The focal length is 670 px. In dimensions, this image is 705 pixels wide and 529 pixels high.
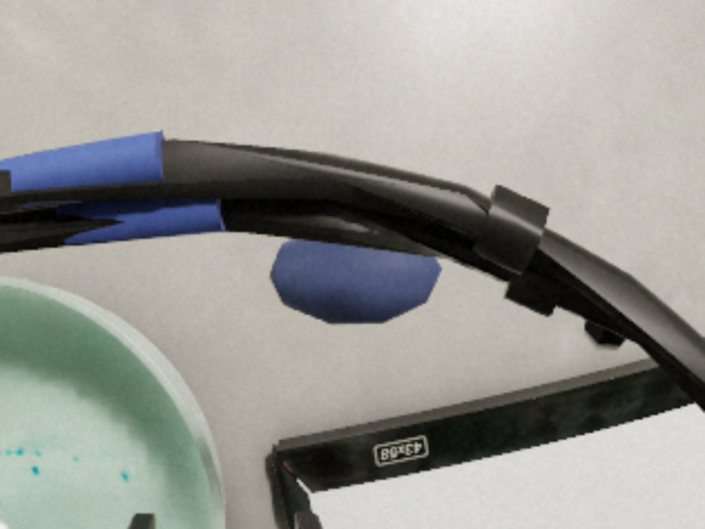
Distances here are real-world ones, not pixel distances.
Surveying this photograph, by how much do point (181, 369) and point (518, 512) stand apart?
0.476ft

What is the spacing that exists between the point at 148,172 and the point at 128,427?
0.688 feet

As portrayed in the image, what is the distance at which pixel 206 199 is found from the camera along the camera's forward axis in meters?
0.064

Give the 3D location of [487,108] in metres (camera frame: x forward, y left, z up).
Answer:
(0.257, -0.055, 0.062)

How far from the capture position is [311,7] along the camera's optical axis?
0.832 feet

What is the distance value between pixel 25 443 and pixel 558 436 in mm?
215

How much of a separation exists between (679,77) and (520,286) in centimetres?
24.6

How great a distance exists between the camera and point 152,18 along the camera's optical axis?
0.823 feet

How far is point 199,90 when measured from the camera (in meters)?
0.252

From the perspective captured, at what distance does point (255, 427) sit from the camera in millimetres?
255

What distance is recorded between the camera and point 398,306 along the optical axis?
90 millimetres

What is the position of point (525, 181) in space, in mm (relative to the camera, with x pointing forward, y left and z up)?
(258, -69, 33)

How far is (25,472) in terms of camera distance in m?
0.243

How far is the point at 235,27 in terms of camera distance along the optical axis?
25.2 centimetres

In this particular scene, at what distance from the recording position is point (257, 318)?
254 millimetres

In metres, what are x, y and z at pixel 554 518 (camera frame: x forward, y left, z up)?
(0.245, -0.084, -0.098)

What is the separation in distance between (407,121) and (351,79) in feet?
0.089
